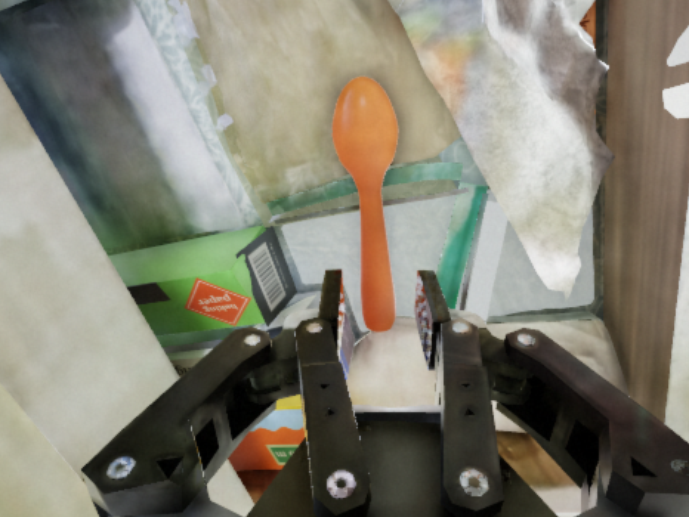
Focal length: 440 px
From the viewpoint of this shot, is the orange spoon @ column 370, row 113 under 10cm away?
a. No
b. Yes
a
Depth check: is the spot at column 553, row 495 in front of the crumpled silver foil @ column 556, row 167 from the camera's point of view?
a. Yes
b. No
b
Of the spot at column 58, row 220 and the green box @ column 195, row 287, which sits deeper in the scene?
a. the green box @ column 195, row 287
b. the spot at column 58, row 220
a
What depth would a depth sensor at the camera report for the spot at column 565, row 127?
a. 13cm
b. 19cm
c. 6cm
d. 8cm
b
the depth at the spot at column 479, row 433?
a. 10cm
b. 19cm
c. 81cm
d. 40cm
a
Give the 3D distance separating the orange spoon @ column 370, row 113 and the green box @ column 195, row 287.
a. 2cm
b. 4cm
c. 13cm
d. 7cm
c
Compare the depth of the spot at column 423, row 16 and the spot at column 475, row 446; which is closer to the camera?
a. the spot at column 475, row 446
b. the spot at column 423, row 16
a
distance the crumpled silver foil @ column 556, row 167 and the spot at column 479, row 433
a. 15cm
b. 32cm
a
